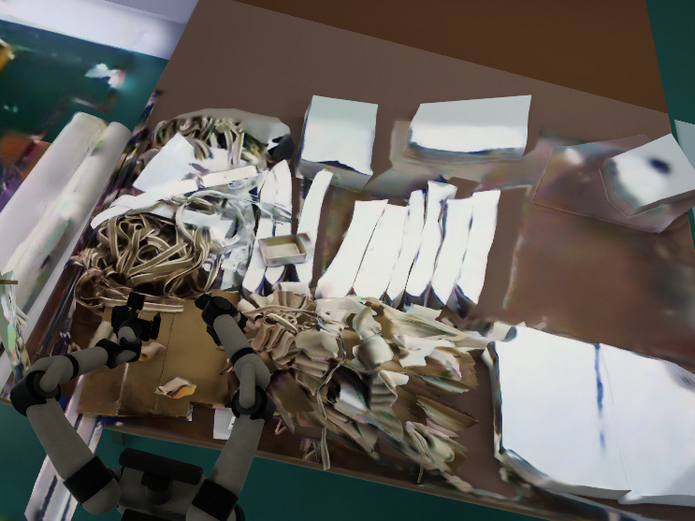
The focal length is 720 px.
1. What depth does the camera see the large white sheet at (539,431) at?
About 2.20 m.
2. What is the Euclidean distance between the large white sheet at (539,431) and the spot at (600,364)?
About 0.37 m.
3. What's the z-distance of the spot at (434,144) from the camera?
About 2.97 m.
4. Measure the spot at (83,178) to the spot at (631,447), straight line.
About 2.51 m.
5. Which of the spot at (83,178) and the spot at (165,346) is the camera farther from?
The spot at (83,178).
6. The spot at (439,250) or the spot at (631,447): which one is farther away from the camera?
The spot at (439,250).
